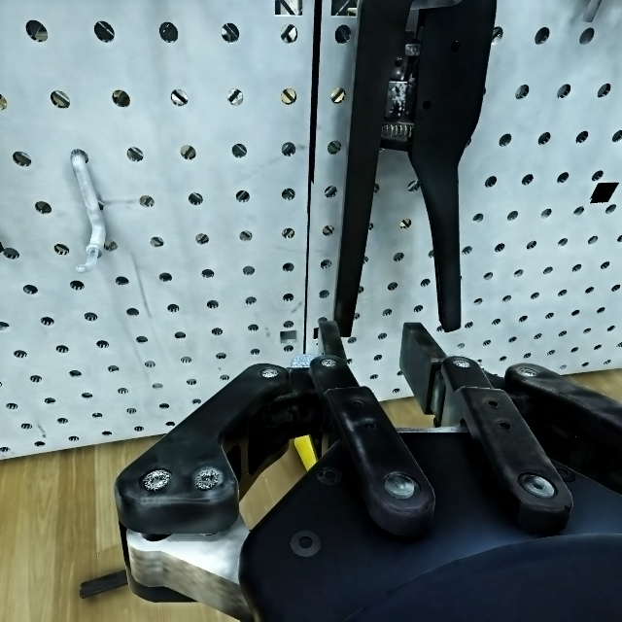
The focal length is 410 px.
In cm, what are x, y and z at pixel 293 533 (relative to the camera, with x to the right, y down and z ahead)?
(-0.3, 3.9, 7.3)

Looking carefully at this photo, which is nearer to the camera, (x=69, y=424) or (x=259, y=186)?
(x=259, y=186)

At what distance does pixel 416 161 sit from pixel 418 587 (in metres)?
0.187

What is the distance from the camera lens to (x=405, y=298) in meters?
0.307

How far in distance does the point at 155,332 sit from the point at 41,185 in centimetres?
11.3

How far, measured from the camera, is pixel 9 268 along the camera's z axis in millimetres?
229

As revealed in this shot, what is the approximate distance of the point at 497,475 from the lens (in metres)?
0.080

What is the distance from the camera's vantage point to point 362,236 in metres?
0.219

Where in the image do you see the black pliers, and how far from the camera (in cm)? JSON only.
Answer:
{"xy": [430, 90], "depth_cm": 17.8}

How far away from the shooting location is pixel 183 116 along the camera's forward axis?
195 millimetres

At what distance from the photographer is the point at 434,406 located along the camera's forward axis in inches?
5.54

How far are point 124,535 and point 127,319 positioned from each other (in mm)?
206

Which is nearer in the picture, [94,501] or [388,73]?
[388,73]

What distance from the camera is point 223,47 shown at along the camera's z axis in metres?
0.180

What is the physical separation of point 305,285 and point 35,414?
22.6 centimetres

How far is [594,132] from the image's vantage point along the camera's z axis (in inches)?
9.65

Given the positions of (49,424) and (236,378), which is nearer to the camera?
(236,378)

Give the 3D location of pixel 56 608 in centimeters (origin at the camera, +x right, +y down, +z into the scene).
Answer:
(-16.5, 19.3, 26.7)
